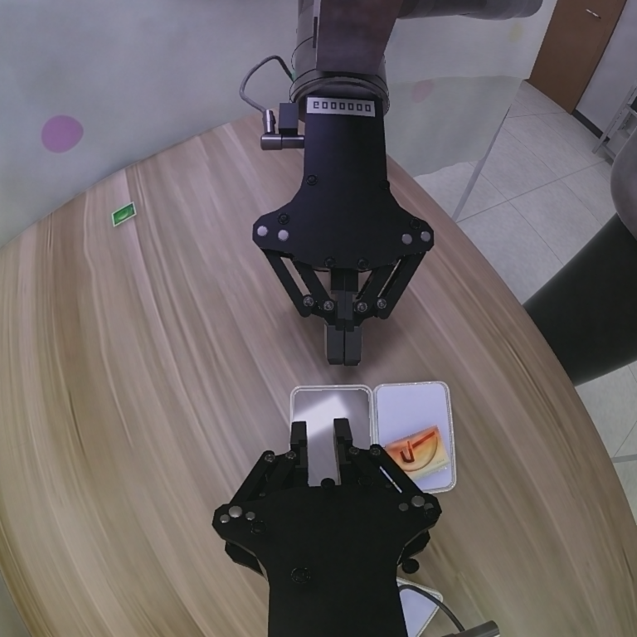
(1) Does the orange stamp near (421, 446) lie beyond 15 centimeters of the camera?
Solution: yes
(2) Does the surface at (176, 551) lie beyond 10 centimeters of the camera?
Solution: yes
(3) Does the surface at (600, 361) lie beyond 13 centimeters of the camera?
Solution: yes
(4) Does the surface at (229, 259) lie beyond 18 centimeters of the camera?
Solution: yes
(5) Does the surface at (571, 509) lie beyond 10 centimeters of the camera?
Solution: yes
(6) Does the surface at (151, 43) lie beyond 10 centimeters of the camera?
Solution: yes
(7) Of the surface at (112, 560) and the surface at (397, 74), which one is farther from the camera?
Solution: the surface at (397, 74)
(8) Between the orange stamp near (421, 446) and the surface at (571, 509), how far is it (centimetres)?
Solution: 16.5 centimeters
